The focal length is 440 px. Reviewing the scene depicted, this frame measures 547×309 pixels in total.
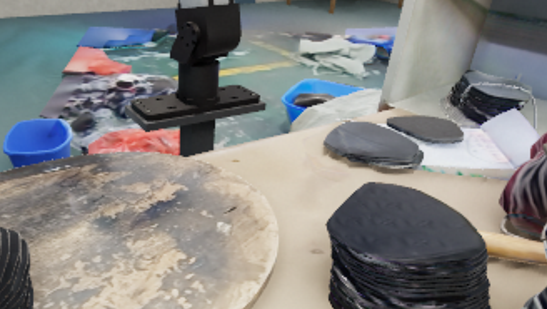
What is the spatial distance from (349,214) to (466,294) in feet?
0.322

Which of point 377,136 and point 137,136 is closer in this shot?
point 377,136

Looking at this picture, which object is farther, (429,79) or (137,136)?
(137,136)

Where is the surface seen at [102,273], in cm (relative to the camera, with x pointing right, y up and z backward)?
(-13.0, -9.0, -32.0)

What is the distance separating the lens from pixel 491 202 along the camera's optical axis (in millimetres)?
518

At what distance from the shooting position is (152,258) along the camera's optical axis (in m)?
0.342

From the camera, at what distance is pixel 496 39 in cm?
93.0

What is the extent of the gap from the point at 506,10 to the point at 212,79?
1.990 ft

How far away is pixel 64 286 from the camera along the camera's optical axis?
0.993ft

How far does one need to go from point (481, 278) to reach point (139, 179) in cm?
31.4

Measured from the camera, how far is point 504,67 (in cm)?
93.2

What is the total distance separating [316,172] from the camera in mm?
534

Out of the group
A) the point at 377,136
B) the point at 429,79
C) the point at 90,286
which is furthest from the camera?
the point at 429,79

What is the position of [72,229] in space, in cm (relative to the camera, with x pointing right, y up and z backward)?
(-17.2, -6.4, -35.9)

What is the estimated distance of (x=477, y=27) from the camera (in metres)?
0.923

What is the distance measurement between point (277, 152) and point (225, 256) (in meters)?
0.235

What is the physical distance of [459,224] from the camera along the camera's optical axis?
1.199 ft
